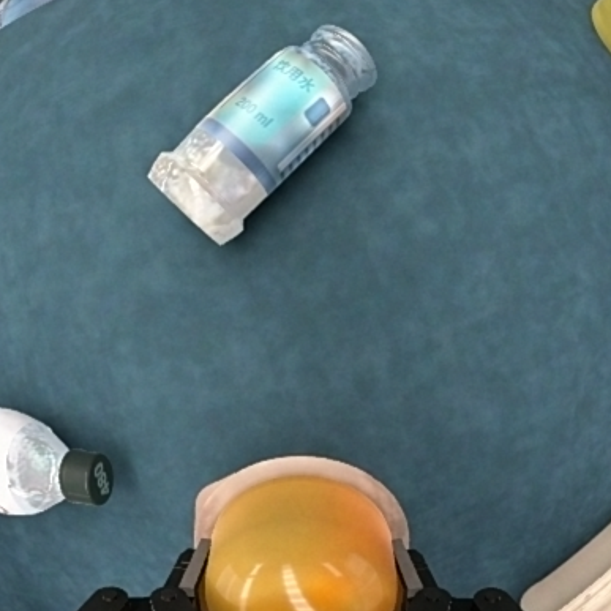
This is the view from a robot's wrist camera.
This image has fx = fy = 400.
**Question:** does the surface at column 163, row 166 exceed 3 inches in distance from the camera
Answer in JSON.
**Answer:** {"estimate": true}

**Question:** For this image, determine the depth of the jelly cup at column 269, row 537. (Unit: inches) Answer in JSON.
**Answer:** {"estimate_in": 4.4}

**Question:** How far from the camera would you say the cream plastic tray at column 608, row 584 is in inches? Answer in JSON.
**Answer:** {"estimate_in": 5.9}

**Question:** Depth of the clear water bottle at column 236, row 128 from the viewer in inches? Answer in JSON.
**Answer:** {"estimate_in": 6.5}

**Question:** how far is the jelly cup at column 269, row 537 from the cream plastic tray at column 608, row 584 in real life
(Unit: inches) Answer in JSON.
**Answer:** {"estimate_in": 8.5}

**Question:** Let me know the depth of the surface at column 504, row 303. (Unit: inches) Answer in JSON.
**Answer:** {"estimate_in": 8.3}

